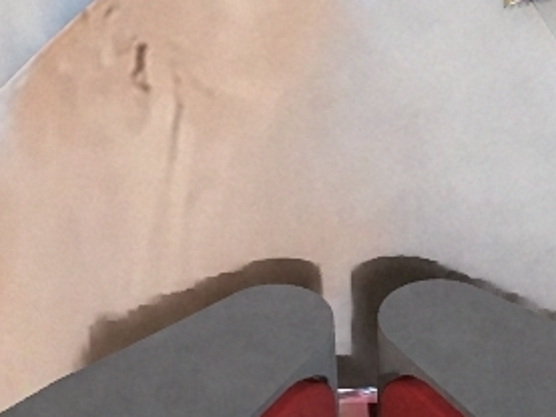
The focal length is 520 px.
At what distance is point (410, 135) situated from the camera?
4.41 inches

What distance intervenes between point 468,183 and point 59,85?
0.336 ft

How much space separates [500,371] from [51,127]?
0.377 ft

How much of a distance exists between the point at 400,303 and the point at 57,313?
0.322 ft

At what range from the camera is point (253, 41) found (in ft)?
0.37

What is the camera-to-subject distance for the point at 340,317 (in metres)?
0.12

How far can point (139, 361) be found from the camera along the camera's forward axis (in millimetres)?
71

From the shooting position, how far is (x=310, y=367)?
0.07 metres

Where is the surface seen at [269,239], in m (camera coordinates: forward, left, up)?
(0.121, 0.002, -0.007)

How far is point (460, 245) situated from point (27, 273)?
113 mm

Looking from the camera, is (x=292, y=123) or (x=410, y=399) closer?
(x=410, y=399)

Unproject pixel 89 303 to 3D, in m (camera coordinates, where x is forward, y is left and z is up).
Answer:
(0.132, 0.050, -0.026)

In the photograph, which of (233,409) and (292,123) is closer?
(233,409)

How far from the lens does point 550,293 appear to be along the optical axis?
0.11 meters

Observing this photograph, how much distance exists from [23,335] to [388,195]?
109 millimetres

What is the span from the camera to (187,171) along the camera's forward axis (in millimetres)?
121

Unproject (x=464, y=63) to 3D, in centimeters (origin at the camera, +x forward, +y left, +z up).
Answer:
(10.7, -4.1, 3.2)

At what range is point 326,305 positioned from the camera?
80 mm

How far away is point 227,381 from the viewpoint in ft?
0.22
